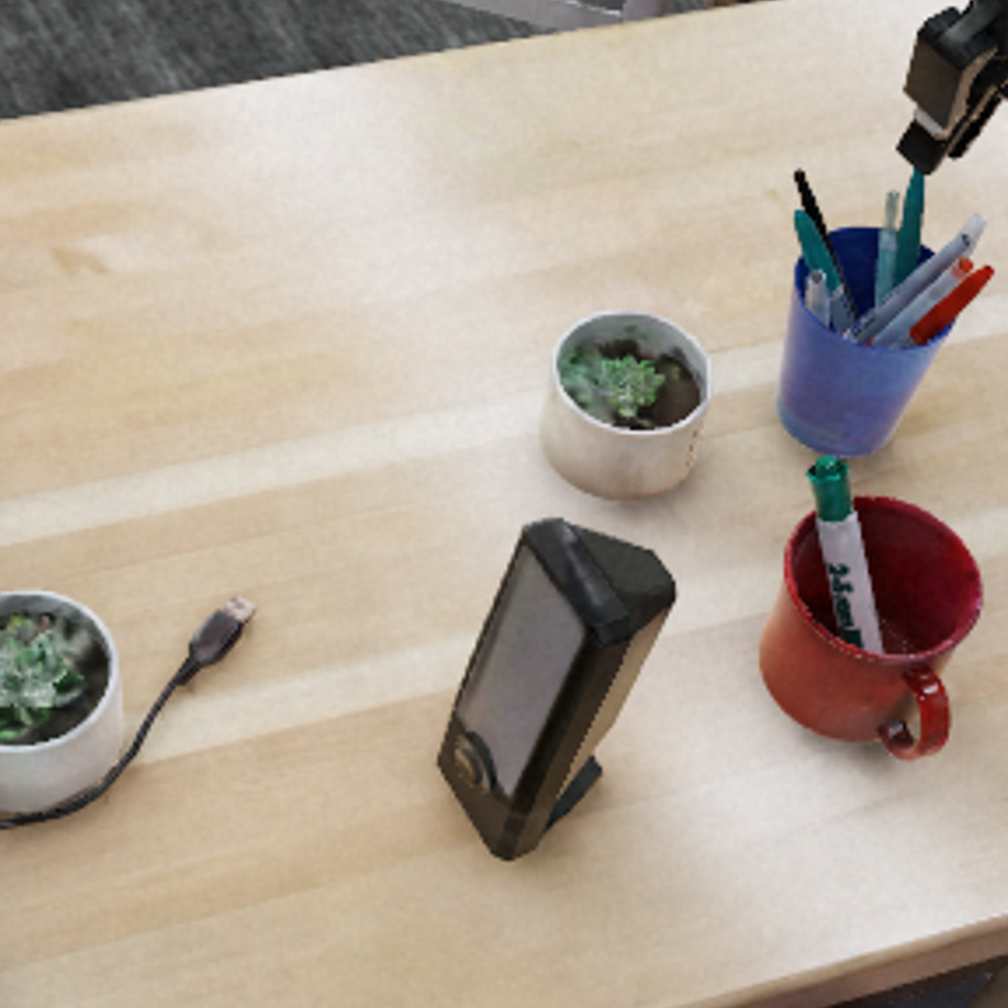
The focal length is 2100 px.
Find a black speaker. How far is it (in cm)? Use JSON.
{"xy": [558, 603], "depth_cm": 80.0}
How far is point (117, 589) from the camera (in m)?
0.976
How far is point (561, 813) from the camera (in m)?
0.921
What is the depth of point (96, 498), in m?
1.006
